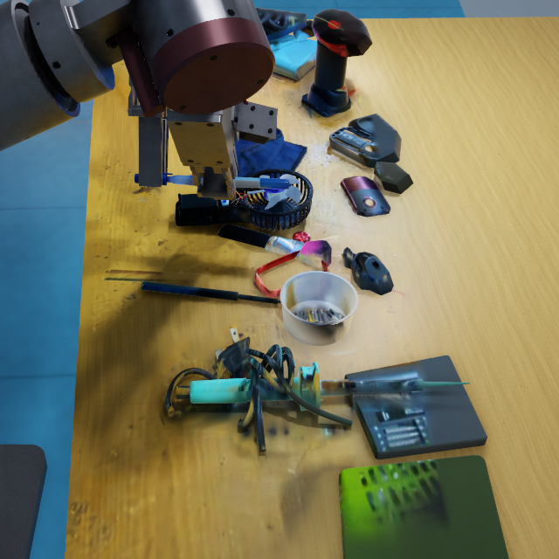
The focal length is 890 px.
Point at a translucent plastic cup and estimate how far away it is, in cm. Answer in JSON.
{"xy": [341, 293], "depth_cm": 80.5}
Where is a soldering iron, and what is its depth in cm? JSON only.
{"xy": [231, 369], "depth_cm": 73.5}
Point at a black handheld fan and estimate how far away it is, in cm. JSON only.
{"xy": [279, 212], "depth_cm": 87.1}
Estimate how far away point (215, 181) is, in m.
0.773
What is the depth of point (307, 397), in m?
0.705
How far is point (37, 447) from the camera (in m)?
1.547
